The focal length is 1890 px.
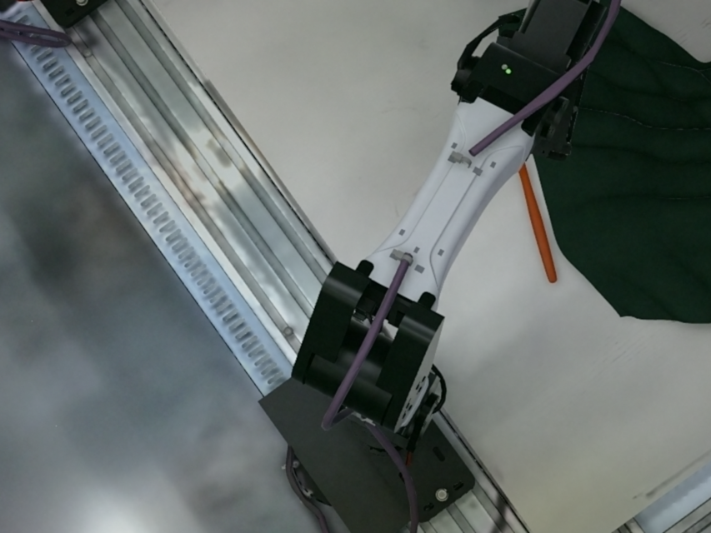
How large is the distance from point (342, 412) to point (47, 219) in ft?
1.747

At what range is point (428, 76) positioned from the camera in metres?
1.878

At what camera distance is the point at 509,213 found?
1.850 m

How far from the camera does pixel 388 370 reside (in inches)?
54.88

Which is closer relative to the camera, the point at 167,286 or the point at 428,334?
the point at 428,334

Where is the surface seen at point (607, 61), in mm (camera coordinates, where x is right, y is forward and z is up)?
(248, 1854, 202)

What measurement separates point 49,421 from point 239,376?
0.193m

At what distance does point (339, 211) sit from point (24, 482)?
0.409m

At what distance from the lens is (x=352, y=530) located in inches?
71.02

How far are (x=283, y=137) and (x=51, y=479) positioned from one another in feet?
1.336

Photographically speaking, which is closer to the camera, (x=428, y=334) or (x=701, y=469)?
(x=428, y=334)

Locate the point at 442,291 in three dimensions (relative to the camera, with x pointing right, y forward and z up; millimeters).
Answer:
(85, 1844, -25)

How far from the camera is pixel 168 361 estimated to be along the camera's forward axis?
73.21 inches

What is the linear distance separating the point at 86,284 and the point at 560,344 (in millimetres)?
473

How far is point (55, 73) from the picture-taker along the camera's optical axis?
76.04 inches

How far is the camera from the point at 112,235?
1.883 meters

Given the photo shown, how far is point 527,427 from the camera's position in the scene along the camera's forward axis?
5.958 feet

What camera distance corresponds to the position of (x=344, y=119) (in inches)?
73.98

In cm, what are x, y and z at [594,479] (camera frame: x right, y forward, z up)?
(22.9, 180.3, -20.4)

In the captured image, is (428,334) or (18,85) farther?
(18,85)

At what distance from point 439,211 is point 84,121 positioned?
1.993 feet
